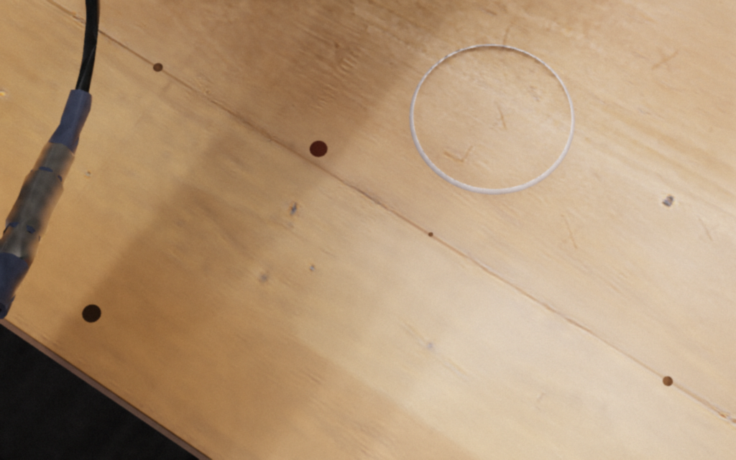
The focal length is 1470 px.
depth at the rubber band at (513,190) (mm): 698
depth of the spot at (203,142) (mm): 710
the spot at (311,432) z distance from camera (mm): 659
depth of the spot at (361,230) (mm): 693
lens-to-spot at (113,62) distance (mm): 726
